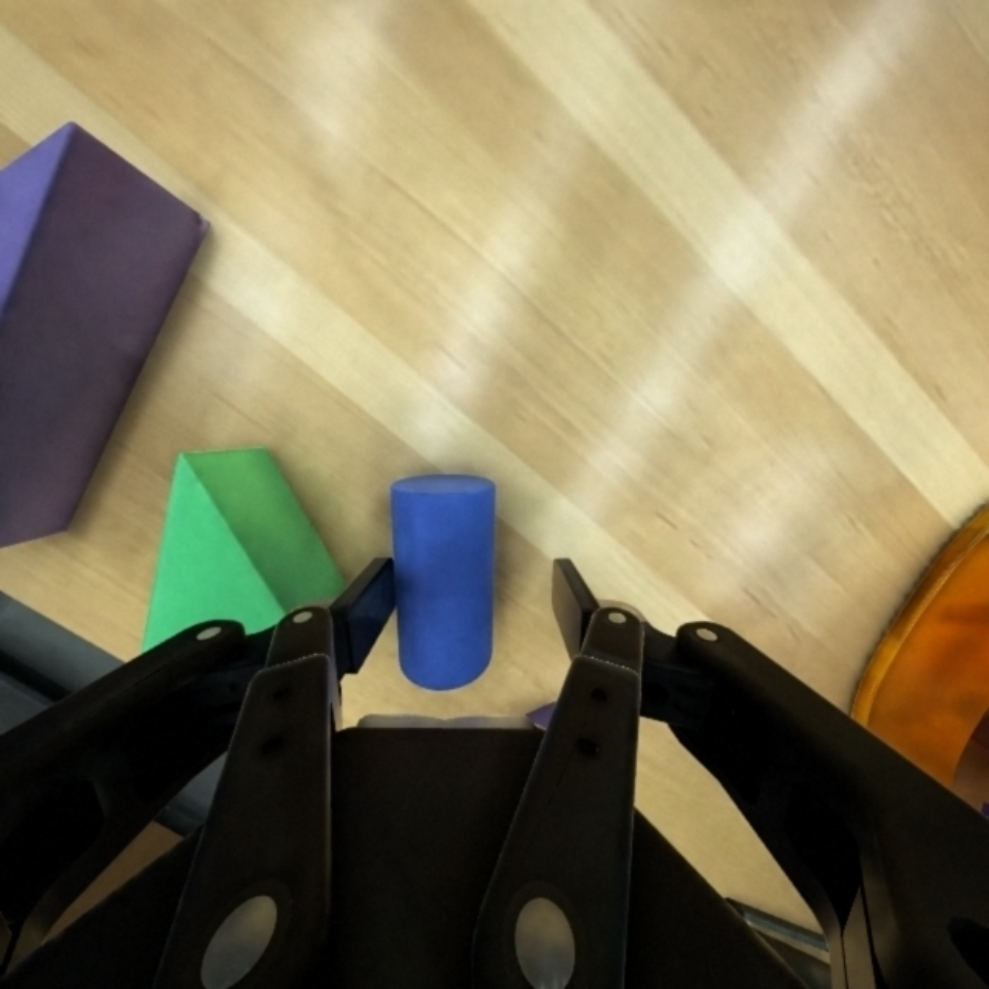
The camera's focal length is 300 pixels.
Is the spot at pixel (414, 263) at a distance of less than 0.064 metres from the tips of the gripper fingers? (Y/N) N
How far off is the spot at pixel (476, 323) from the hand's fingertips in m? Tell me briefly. Approximately 0.102 metres.
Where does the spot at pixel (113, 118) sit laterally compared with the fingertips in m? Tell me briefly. 0.126 metres to the left, roughly.
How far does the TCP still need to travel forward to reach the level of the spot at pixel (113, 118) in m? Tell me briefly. The spot at pixel (113, 118): 0.014 metres.
